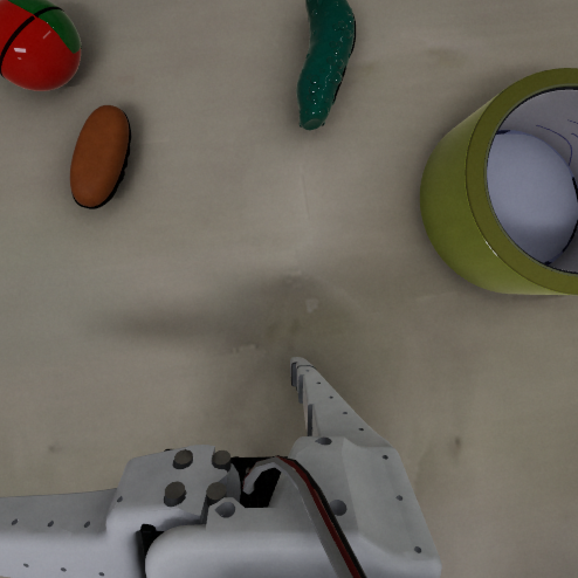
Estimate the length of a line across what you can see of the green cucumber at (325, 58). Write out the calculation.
Actual size: about 2.1 cm
Edge pixels: (305, 56), (348, 61)
Size in the image = sqrt((348 - 305)^2 + (61 - 56)^2) = 43 px
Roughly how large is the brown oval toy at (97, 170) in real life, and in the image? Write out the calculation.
Actual size: about 5.0 cm
Edge pixels: (90, 209), (111, 105)
Size in the image = sqrt((111 - 90)^2 + (209 - 105)^2) = 106 px
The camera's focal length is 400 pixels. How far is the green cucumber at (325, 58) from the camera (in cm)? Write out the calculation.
Distance = focal length * actual size / size in the image = 400 * 2.1 / 43 = 19.5 cm
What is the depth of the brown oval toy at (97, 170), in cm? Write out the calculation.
Distance = focal length * actual size / size in the image = 400 * 5.0 / 106 = 18.9 cm
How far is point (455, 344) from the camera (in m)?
0.208
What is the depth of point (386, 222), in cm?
21.1
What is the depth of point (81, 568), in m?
0.100
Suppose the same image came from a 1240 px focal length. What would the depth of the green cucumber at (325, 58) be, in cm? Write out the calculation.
Distance = focal length * actual size / size in the image = 1240 * 2.1 / 43 = 60.6 cm
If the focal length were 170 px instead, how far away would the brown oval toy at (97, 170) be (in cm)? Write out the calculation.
Distance = focal length * actual size / size in the image = 170 * 5.0 / 106 = 8.0 cm
